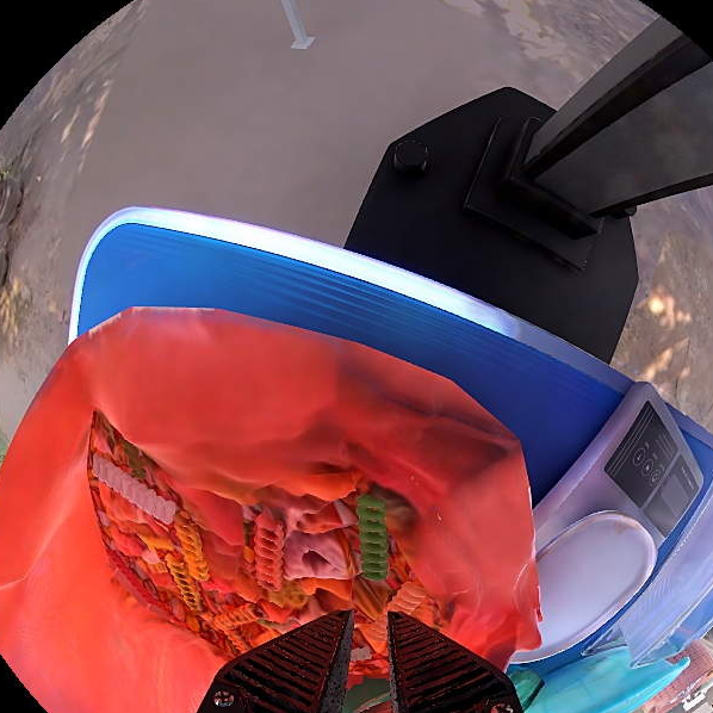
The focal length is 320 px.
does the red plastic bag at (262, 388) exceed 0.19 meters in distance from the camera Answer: No
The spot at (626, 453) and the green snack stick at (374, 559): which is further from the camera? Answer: The spot at (626, 453)
